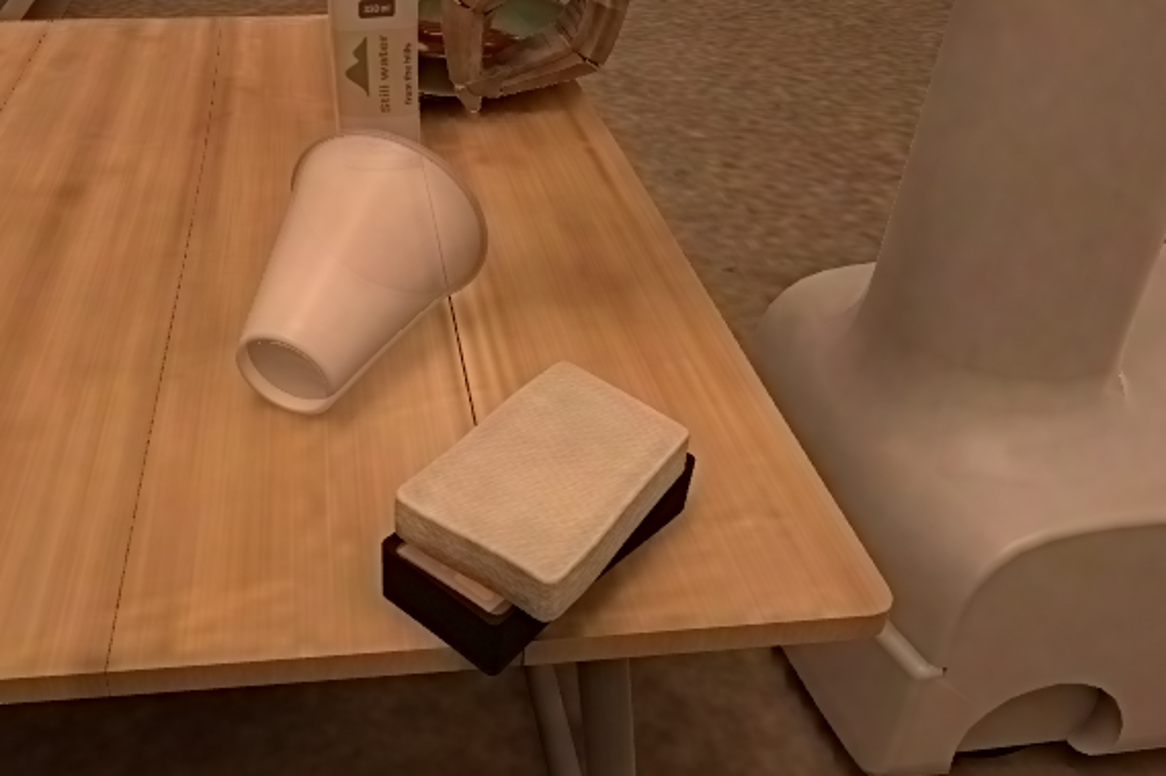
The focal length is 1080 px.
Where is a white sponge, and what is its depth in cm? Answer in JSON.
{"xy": [544, 451], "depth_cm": 42.2}
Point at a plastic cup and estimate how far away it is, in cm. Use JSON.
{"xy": [380, 230], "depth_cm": 51.8}
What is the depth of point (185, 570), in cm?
43.1
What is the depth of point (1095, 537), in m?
0.712
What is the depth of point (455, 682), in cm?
93.7
